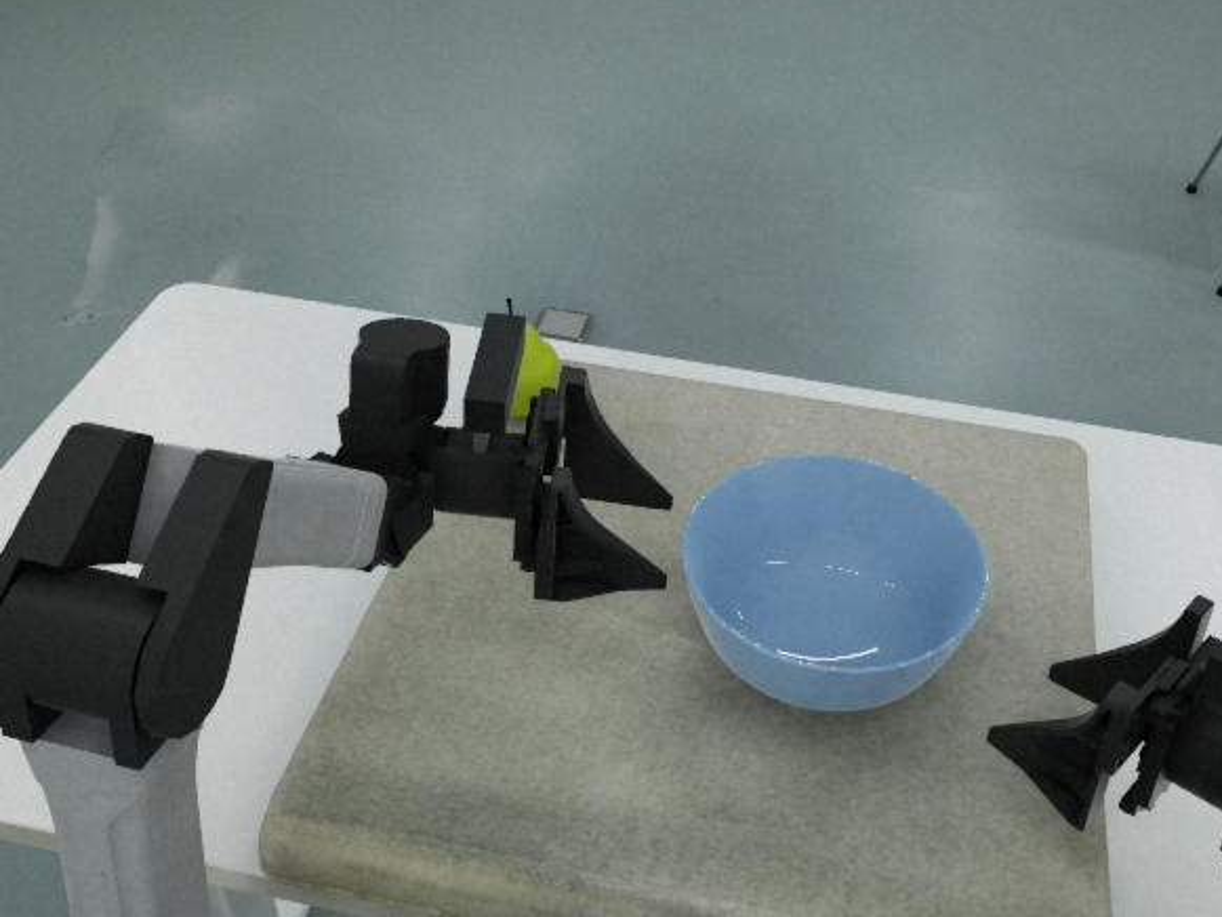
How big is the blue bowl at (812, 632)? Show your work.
Physical size ≈ 19.7 cm
Opposite edges: (685, 582), (988, 582)
Apparent size = 988 - 685 = 303 px
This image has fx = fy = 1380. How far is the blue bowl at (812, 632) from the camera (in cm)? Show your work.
Distance = focal length · physical size / apparent size = 1380 · 19.7 / 303 = 89.7 cm
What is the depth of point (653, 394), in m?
1.163
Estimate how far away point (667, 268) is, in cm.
279.9
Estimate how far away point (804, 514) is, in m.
0.995
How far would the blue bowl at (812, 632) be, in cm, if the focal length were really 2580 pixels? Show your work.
Distance = focal length · physical size / apparent size = 2580 · 19.7 / 303 = 167.7 cm
